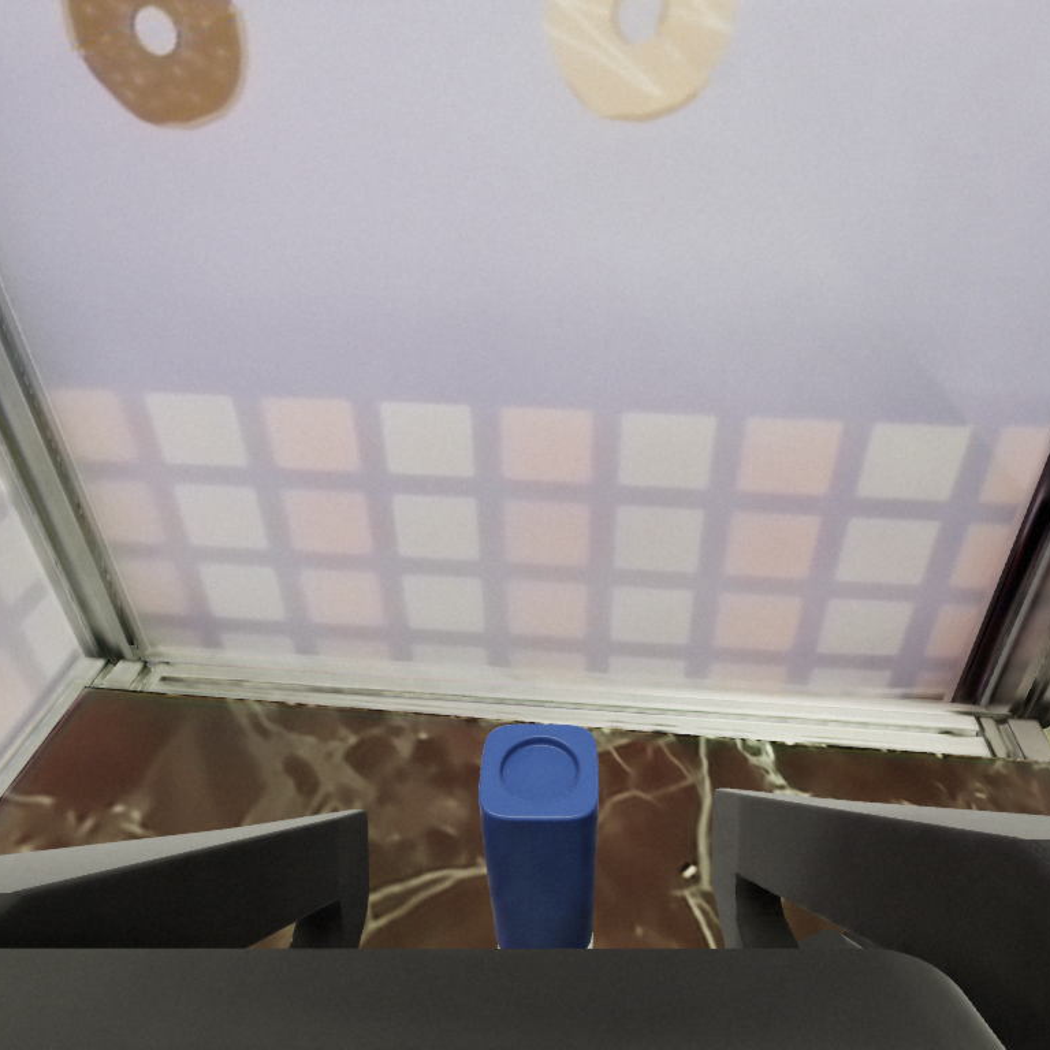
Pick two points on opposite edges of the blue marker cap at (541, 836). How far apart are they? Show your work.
True size ≈ 1.5 cm
Edges: (482, 836), (597, 836)
Size in pixels = 597 - 482 = 115 px
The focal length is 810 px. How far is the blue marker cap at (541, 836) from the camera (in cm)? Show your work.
Depth = focal length · true size / size in pixels = 810 · 1.5 / 115 = 10.6 cm
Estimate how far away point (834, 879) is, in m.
0.07
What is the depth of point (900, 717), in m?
0.57
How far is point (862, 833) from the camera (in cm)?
6.5
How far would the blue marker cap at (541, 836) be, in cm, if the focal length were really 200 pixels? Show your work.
Depth = focal length · true size / size in pixels = 200 · 1.5 / 115 = 2.6 cm
